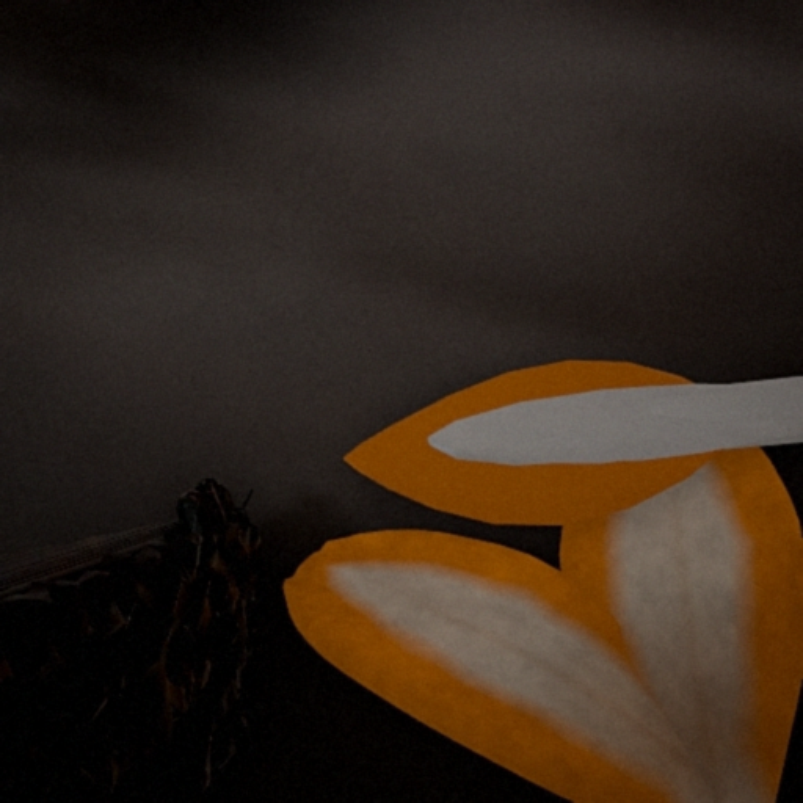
the spot at pixel x=432, y=428 offset from fingertips: left 1.0 cm, then up 1.1 cm, then forward 1.2 cm
sideways offset of the spot at pixel x=421, y=414 from fingertips: left 1.1 cm
axial distance tip to the spot at pixel x=421, y=414: 1.5 cm
the spot at pixel x=664, y=397 gripper-relative location: right 1.3 cm, then up 1.7 cm, then forward 0.5 cm
